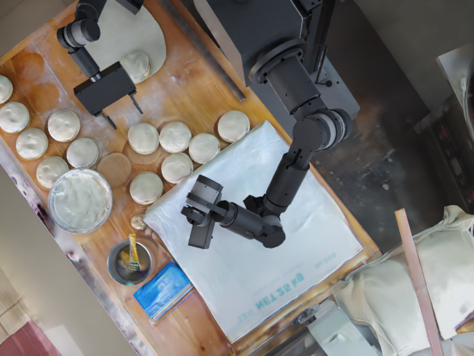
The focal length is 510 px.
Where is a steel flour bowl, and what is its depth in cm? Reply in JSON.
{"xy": [74, 207], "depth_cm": 160.4}
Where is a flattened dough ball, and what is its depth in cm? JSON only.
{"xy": [86, 151], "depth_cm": 162.5}
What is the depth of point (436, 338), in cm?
142.3
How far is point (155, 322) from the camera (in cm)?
157.0
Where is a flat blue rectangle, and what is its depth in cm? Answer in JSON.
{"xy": [154, 300], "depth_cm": 157.6}
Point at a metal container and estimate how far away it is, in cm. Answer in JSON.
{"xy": [118, 253], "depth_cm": 159.5}
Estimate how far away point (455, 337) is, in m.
1.506
